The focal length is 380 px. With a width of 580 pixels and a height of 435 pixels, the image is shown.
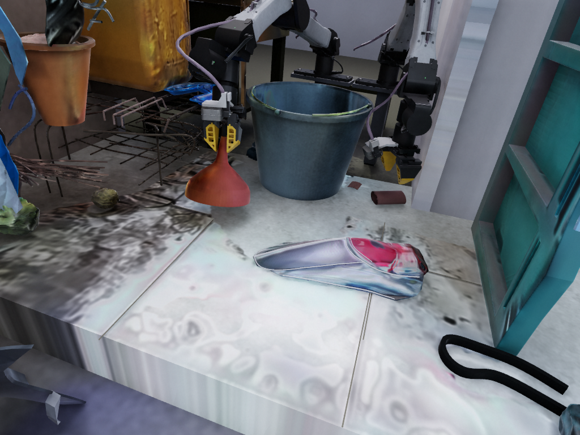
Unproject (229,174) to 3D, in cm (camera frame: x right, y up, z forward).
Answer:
(-13.9, 10.0, 87.5)

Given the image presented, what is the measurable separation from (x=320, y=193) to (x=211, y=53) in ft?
1.492

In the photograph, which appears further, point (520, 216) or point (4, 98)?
point (4, 98)

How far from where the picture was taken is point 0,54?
2.265ft

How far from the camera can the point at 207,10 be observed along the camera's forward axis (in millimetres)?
1165

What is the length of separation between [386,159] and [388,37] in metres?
0.395

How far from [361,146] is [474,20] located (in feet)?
2.507

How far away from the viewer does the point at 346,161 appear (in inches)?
40.35

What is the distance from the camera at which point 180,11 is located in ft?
3.417

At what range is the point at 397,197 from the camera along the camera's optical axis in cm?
105.9

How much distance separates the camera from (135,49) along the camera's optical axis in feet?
3.231

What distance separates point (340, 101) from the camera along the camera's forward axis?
1.142 meters

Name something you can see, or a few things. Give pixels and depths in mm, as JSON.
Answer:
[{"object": "black strap", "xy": [520, 384], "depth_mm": 585}, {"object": "brown sandpaper roll", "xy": [383, 197], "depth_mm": 1052}, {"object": "red funnel", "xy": [221, 192], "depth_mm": 845}, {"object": "dark round bucket", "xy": [290, 150], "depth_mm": 952}, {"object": "rusty metal wire rack", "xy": [168, 120], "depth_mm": 899}]

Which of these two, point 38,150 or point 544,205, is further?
point 38,150

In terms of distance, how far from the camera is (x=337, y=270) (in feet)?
2.501

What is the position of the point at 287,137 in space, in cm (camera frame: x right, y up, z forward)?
(-0.6, 19.5, 93.2)

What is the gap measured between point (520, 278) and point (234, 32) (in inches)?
29.04

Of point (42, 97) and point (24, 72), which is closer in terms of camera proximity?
point (24, 72)
